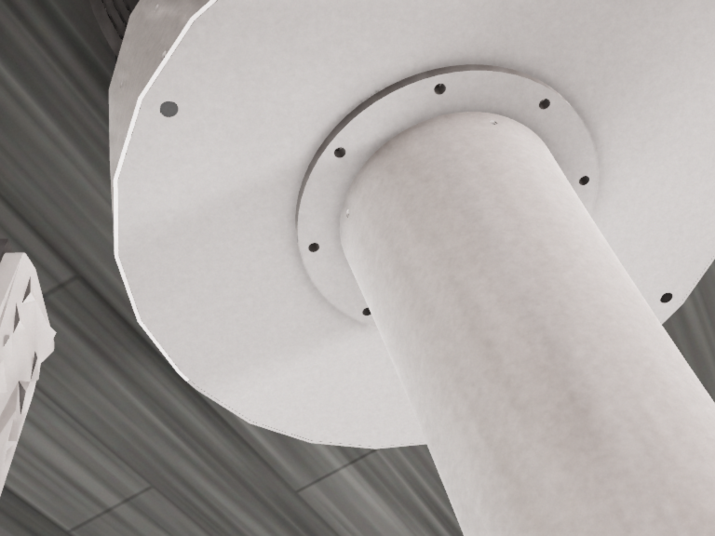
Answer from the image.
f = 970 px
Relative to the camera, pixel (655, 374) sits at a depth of 52 centimeters.
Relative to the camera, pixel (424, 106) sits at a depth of 71 centimeters.
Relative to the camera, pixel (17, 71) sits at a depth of 100 centimeters.
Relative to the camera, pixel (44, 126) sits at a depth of 104 centimeters.
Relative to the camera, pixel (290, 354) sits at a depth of 84 centimeters.
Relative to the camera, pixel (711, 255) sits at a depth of 89 centimeters.
